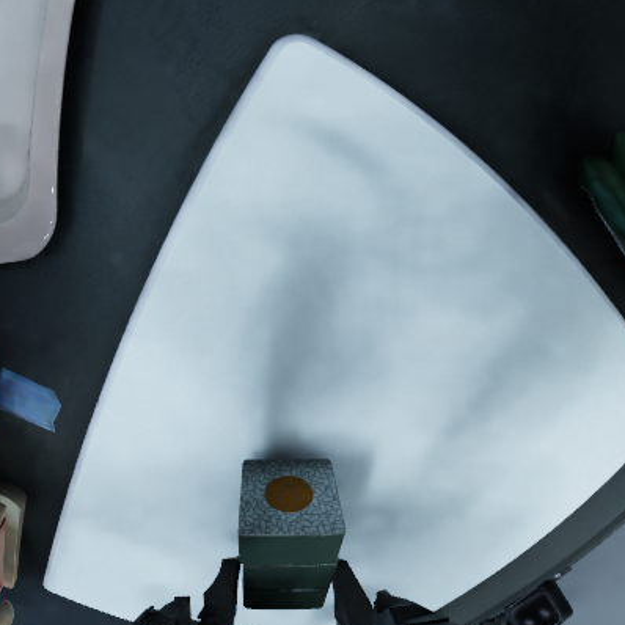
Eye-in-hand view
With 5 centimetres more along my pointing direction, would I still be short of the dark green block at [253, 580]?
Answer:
No
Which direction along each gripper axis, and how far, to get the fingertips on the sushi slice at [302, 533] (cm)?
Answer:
0.7 right, 2.0 up and 1.6 forward
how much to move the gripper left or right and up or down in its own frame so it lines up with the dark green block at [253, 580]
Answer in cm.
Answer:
1.0 left and 1.2 down
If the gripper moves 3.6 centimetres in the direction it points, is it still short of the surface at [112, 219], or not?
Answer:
No
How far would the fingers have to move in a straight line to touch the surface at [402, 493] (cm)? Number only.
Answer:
8.4
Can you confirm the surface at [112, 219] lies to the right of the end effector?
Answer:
No
